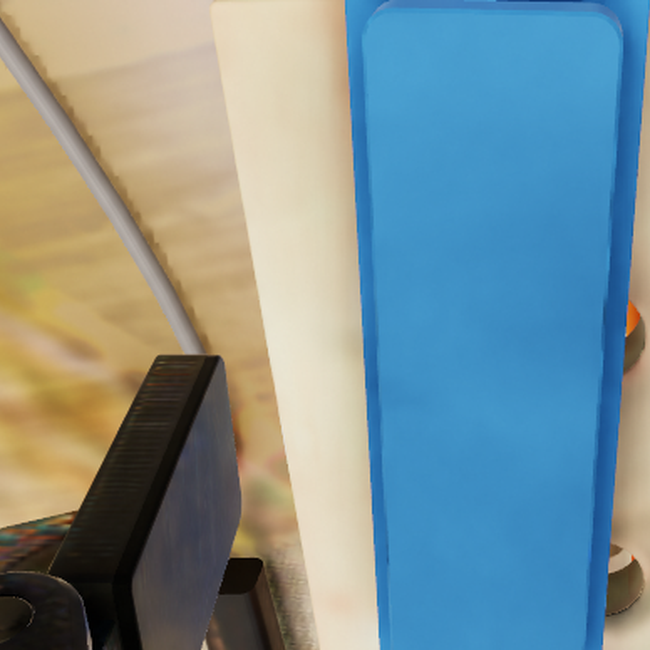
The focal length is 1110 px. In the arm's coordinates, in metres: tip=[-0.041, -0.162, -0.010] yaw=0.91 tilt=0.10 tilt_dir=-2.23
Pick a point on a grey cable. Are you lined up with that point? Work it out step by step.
Grey cable: pixel (99, 183)
Spot straight below the gripper: (473, 382)
Gap right in the picture ≈ -0.103 m
Gap up in the picture ≈ -0.028 m, ignoring height (the point only appears above the landing spot because of the viewpoint)
Picture right, in the arm's axes = (cos(yaw), sin(yaw)) = (cos(0.91), sin(0.91)) = (0.614, 0.790)
Picture up, in the arm's axes = (-sin(yaw), cos(yaw)) = (-0.790, 0.614)
Move = gap right × picture right + gap up × picture up = -0.103 × (0.614, 0.790) + (-0.028) × (-0.790, 0.614) = (-0.041, -0.099) m
Target = tip + move = (-0.041, -0.162) + (-0.041, -0.099) = (-0.082, -0.261) m
Length of the move = √((-0.041)² + (-0.099)²) = 0.107 m
Lined up (within 0.02 m)? 0.107 ≥ 0.02, so no
